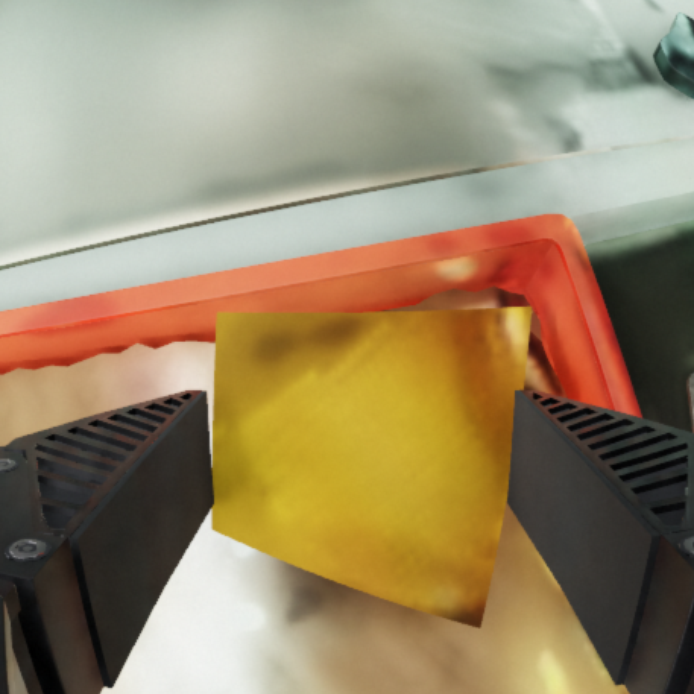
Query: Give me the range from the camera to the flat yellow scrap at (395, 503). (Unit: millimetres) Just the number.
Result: 130
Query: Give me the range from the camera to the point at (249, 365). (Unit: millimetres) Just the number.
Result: 138
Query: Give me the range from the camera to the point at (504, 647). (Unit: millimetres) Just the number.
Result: 157
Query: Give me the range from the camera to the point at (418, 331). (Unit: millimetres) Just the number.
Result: 139
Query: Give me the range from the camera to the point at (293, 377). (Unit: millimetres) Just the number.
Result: 137
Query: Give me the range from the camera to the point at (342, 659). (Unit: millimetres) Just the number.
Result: 157
